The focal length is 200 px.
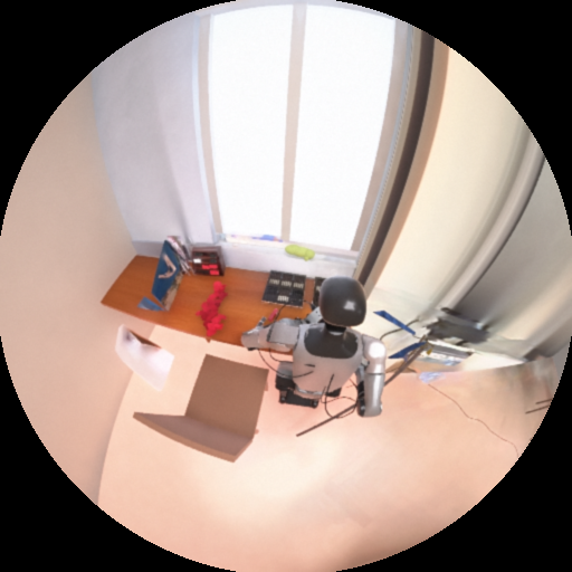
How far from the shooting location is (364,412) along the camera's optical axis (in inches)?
18.77

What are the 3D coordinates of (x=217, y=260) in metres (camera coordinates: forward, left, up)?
(1.158, 0.417, 0.152)

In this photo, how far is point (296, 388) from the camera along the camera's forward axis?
76.3cm

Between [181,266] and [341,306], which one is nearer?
[341,306]

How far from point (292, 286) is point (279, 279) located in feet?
0.30

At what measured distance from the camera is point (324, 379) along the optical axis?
582mm

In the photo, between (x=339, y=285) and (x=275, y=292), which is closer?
(x=339, y=285)

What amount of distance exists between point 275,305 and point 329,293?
2.232ft

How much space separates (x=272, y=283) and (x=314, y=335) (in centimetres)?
66.9

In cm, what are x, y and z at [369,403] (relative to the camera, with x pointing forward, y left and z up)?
(47.7, -24.2, -34.3)

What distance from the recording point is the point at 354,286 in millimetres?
414

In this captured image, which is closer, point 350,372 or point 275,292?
point 350,372

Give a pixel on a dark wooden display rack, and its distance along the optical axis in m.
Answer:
[202,255], 1.123 m

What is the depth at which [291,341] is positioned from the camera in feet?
1.80

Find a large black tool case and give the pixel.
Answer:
[269, 291]

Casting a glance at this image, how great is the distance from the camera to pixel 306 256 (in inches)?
43.66

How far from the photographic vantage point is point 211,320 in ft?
3.18

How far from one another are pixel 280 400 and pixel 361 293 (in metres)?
1.23

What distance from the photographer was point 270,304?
3.524 ft

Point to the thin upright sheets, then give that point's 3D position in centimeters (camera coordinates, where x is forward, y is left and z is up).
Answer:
(184, 267), at (118.7, 65.9, 12.0)
